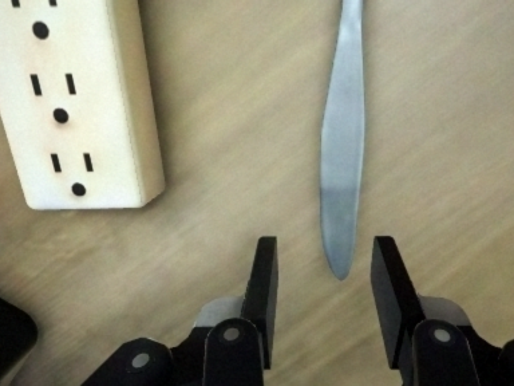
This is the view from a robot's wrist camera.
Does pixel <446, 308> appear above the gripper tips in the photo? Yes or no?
no
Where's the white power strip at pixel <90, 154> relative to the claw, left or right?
left
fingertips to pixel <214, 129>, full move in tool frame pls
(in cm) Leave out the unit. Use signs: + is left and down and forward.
[4.9, -3.3, 5.1]
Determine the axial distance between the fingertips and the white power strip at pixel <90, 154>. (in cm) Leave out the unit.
2.3
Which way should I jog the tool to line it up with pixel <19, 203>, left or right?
left
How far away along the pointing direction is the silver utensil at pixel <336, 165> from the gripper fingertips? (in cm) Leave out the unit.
4.5
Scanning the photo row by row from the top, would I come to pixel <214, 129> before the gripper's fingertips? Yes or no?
yes
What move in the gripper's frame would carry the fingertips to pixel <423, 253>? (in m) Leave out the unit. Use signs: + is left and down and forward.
[-0.053, 0.030, 0.040]
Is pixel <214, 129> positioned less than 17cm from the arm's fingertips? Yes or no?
yes
